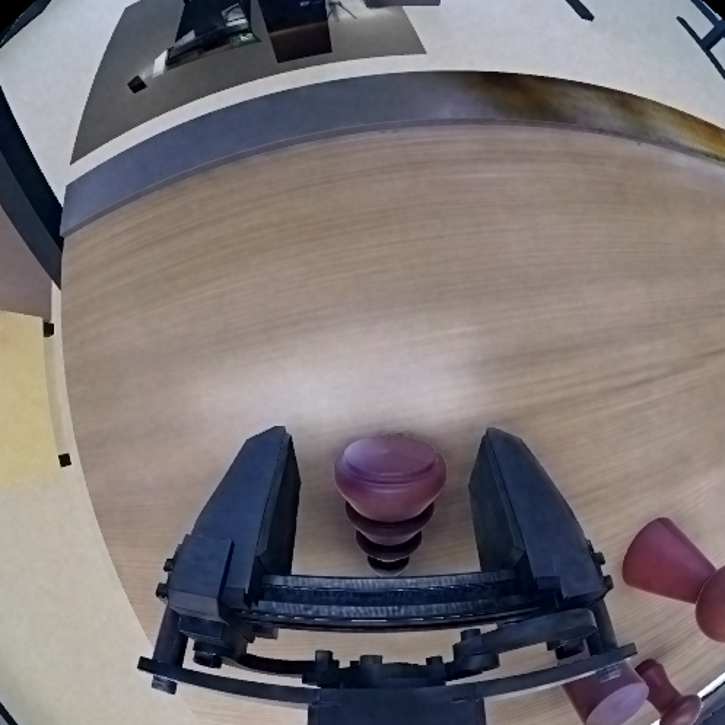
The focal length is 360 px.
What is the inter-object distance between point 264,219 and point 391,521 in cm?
11.5

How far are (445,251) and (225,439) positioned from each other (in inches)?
4.17

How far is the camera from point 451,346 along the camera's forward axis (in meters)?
0.121

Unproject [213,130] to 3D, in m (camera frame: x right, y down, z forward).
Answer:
(-0.065, -0.103, 0.125)

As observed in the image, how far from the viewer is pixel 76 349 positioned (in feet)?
0.417

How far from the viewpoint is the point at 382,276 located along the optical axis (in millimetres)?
123

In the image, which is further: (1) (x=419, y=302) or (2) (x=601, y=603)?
(1) (x=419, y=302)

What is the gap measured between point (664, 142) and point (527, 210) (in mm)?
118

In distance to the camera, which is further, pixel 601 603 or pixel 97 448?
pixel 97 448

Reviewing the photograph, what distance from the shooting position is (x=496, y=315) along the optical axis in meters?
0.121

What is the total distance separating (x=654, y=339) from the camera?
118 millimetres

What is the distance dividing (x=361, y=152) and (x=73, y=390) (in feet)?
0.534

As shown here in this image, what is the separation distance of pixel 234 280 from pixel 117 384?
0.221 ft

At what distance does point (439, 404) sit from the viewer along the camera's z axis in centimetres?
12.0

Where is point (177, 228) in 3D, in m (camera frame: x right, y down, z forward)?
(-0.077, -0.057, 0.128)

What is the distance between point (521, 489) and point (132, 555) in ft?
0.530

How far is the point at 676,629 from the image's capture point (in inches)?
4.22

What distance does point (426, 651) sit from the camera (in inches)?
4.50

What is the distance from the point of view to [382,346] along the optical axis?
0.122m

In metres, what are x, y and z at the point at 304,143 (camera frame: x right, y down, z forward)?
(-0.024, -0.092, 0.128)

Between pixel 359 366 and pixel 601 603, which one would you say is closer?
pixel 601 603
